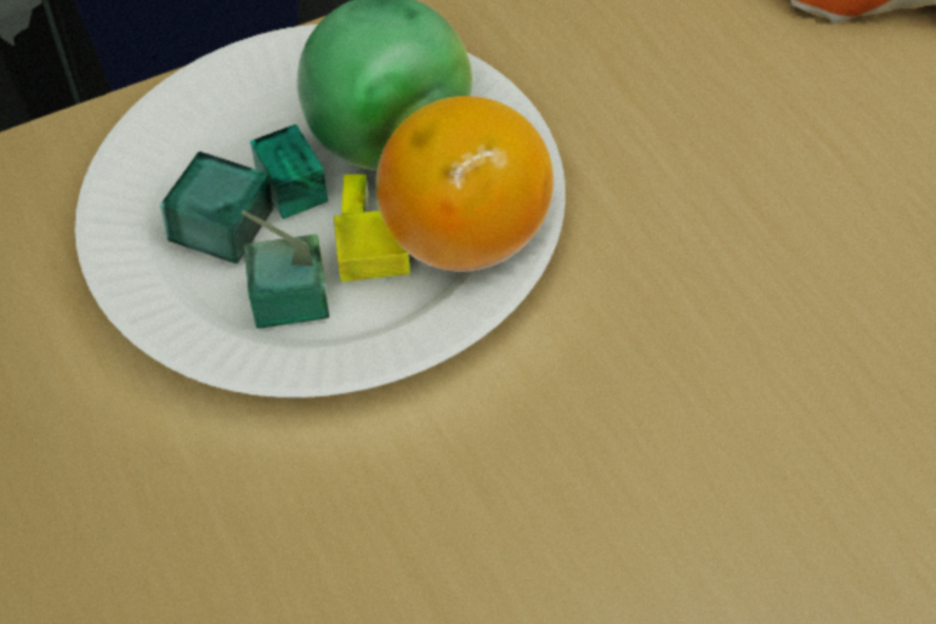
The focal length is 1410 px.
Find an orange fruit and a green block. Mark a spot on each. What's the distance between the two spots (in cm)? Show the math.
Orange fruit: pixel (498, 165), depth ≈ 60.4 cm
Green block: pixel (291, 161), depth ≈ 66.8 cm
Difference across the image ≈ 10.0 cm
Depth difference = 66.8 − 60.4 = 6.4 cm
Distance = √(difference across the image² + depth difference²) = √(10.0² + 6.4²) = 11.9 cm
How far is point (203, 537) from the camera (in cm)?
58.0
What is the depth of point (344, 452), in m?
0.605
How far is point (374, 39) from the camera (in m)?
0.643
